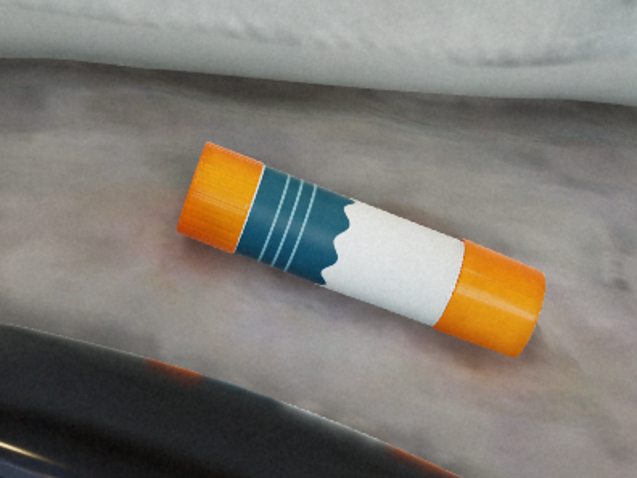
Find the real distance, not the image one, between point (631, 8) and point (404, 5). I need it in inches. Approx. 3.3 in.
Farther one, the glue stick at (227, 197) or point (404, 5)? Point (404, 5).
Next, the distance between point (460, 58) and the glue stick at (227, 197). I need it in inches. Approx. 5.9 in.
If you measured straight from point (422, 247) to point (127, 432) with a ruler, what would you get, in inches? Approx. 4.8 in.
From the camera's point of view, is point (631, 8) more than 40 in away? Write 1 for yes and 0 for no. 0
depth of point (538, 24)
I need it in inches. Approx. 17.7 in.
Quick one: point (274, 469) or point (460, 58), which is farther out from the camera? Point (460, 58).
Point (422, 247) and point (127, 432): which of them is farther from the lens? Point (422, 247).
